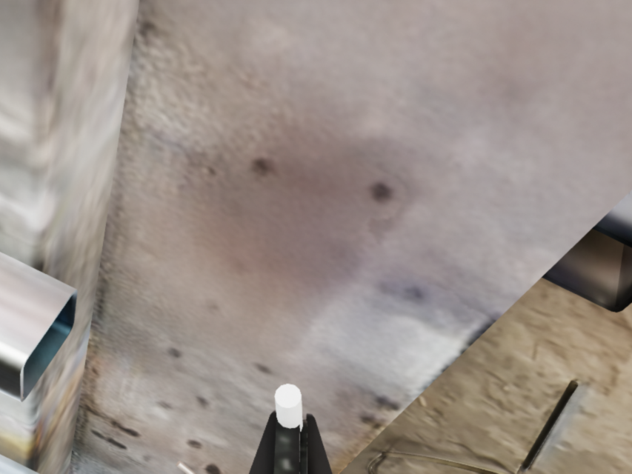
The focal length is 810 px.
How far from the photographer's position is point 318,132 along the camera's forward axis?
187mm

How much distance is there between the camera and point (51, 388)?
11.09 inches

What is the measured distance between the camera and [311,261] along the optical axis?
0.22 m

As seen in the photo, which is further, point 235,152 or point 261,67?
point 235,152

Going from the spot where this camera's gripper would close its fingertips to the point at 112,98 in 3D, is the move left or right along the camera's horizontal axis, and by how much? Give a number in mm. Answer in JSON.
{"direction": "left", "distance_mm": 45}

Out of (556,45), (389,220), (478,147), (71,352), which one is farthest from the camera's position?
(71,352)

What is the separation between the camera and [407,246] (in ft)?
0.67

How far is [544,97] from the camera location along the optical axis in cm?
16.0

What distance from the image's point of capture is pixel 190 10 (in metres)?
0.17

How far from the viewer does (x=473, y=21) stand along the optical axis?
0.15 m

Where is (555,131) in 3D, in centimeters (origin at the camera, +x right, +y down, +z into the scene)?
(4.8, -2.1, 16.5)

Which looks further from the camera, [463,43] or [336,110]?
[336,110]

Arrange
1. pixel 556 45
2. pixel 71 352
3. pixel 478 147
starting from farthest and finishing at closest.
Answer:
1. pixel 71 352
2. pixel 478 147
3. pixel 556 45

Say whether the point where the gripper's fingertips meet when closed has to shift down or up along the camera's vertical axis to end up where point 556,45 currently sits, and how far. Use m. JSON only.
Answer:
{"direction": "up", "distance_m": 0.056}

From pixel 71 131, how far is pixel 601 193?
114 mm

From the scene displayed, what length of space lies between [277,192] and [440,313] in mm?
56

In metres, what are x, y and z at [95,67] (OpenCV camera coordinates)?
(-0.046, -0.036, 0.170)

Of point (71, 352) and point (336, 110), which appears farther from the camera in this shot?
point (71, 352)

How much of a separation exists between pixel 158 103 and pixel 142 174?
0.03 meters

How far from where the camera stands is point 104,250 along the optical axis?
0.840 feet

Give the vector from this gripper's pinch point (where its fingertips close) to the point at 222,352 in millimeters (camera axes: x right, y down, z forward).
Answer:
(-29, 18, 177)

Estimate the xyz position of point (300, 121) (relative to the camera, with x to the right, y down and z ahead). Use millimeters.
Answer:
(-4, -27, 187)

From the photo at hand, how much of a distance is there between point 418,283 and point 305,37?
0.250 ft

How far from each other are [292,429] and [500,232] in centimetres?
11.4

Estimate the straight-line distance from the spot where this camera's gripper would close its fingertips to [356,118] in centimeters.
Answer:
9.4

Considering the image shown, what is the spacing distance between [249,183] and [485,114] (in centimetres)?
6.7

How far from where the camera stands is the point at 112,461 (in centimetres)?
39.1
